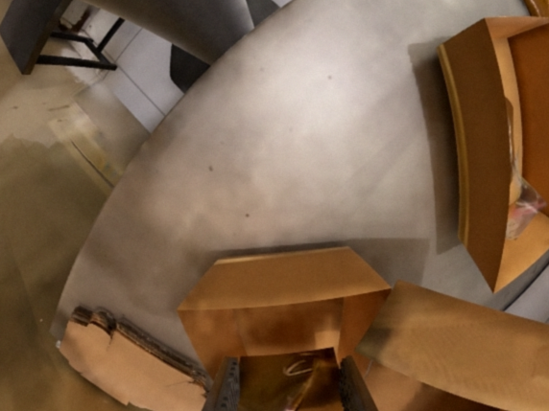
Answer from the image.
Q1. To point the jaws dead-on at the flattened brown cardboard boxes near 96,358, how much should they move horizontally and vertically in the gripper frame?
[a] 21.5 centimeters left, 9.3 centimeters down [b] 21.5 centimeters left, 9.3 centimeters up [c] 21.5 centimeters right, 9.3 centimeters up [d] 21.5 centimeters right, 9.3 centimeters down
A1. a

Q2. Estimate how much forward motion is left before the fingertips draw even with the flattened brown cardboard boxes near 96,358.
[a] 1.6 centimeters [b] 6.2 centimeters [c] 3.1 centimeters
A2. b

